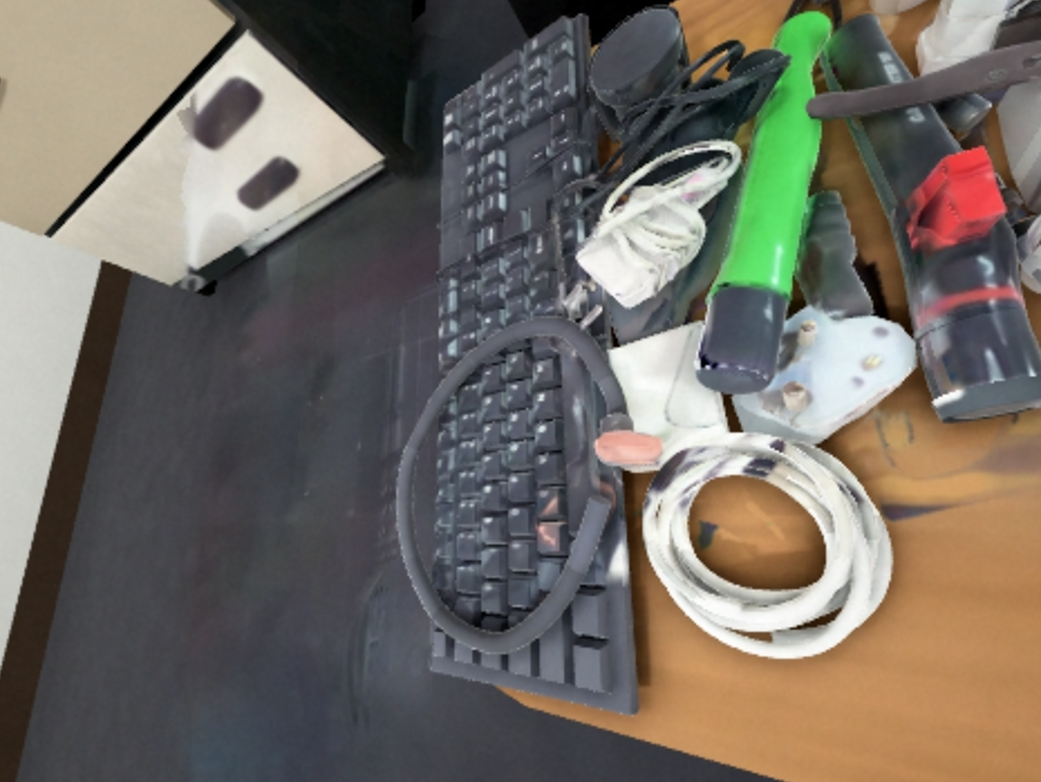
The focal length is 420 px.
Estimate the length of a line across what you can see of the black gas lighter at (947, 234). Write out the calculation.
Actual size ≈ 12.7 cm
Edges: (908, 107), (1002, 414)
Apparent size = √((1002 − 908)² + (414 − 107)²) = 321 px
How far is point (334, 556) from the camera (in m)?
0.728
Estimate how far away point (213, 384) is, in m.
1.148
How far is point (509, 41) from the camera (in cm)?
73.0
